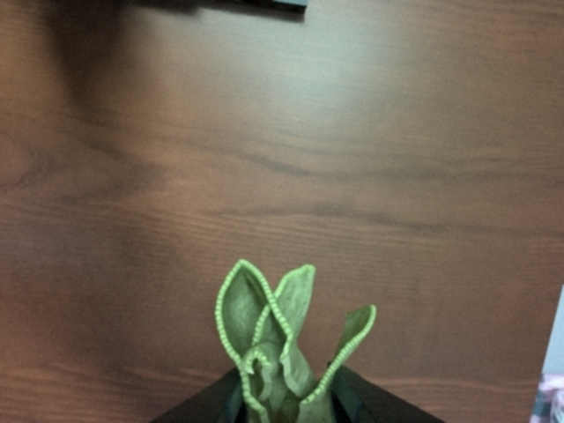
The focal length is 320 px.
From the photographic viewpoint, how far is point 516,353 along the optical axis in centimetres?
39.2

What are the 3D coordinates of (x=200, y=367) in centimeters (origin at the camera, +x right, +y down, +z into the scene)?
(-9.3, 17.8, 36.0)

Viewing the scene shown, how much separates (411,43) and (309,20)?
0.348 feet

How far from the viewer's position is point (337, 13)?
12.28 inches

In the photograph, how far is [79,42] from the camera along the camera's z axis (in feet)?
0.975

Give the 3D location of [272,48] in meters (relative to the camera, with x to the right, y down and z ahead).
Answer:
(-0.009, -0.161, 0.312)

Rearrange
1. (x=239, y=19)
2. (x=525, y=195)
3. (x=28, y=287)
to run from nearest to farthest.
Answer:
(x=239, y=19)
(x=28, y=287)
(x=525, y=195)

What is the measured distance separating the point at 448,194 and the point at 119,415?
1.471 feet

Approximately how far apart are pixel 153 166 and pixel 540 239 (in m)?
0.442

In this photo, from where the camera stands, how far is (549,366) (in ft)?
1.821

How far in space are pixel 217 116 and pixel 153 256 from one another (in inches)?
6.33

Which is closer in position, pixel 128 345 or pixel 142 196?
pixel 142 196

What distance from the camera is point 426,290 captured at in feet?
1.208

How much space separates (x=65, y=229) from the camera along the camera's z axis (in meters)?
0.323

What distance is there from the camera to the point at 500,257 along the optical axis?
1.212ft

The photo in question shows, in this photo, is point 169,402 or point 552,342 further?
point 552,342

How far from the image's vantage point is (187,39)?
304mm
